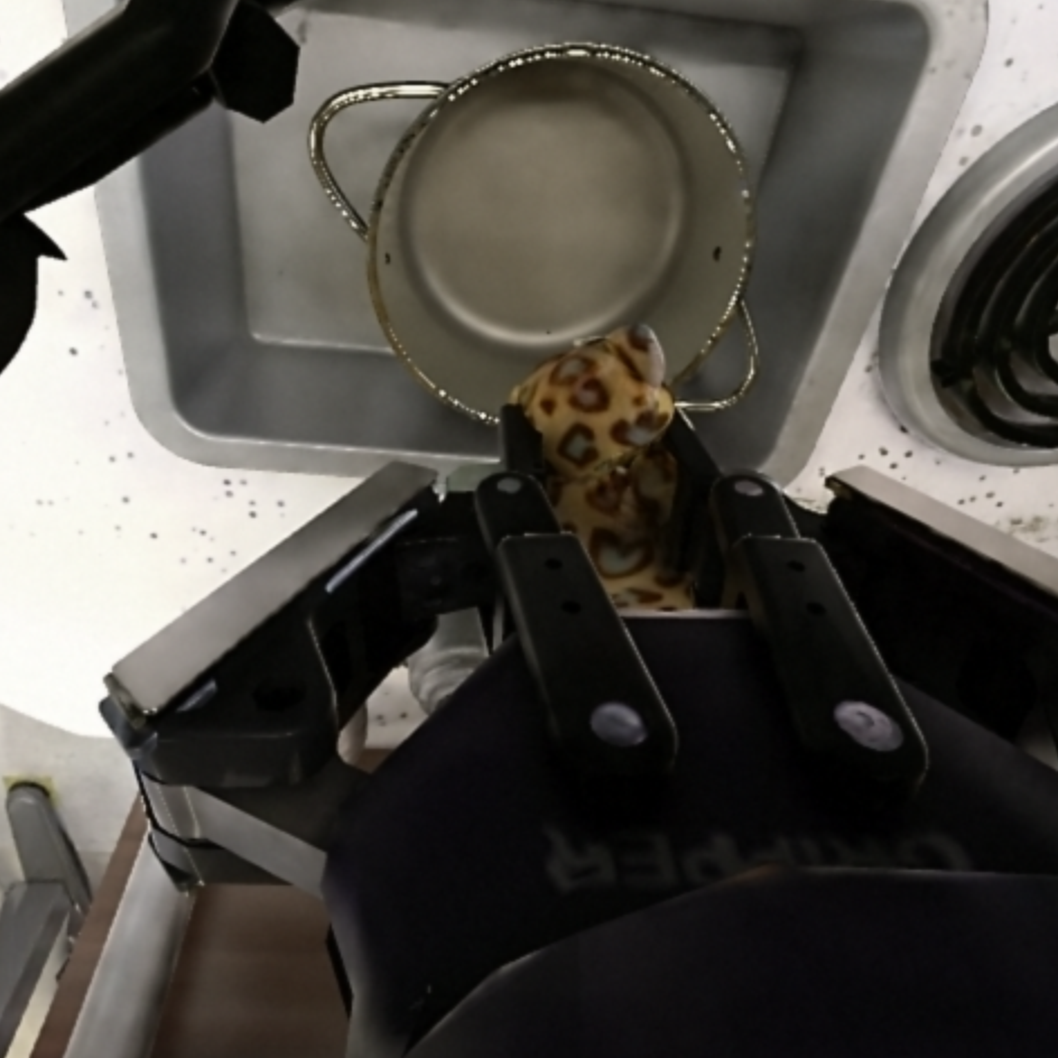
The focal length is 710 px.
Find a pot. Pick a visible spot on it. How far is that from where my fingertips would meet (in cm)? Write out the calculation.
Where the fingertips would meet: at (589, 440), depth ≈ 17.0 cm
Pot: at (483, 283), depth ≈ 30.4 cm
Ahead = object depth - fingertip depth = 30.4 - 17.0 = 13.4 cm
Right of the fingertips ≈ -2.4 cm
Down from the fingertips ≈ -7.0 cm
Total distance = √(ahead² + right² + down²) = √(13.4² + (-2.4)² + (-7.0)²) = 15.3 cm
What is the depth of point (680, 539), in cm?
13.9
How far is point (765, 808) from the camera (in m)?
0.071
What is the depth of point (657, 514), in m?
0.145
